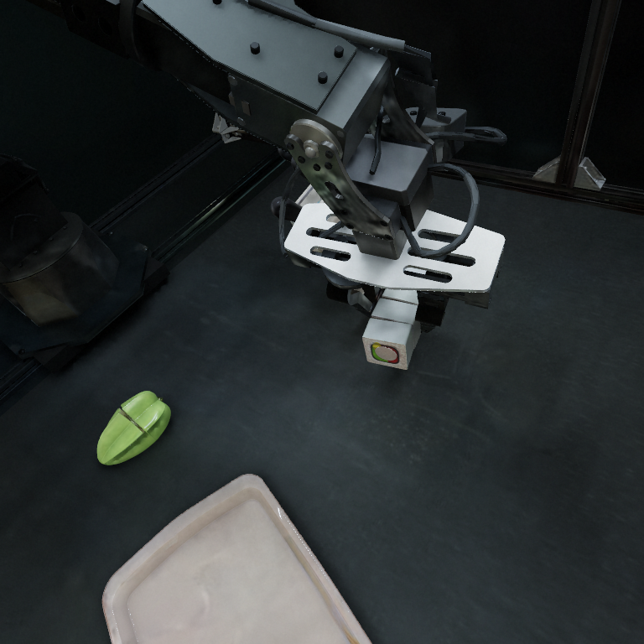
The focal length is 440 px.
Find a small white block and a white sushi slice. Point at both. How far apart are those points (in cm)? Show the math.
Small white block: at (397, 354), depth ≈ 36.4 cm
White sushi slice: at (393, 308), depth ≈ 37.6 cm
Gap in the image plane ≈ 3.8 cm
Depth gap = 37.6 − 36.4 = 1.2 cm
Distance = √(gap in the image plane² + depth gap²) = √(3.8² + 1.2²) = 4.0 cm
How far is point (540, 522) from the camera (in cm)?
32.3
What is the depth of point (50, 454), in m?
0.457
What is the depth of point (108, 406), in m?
0.482
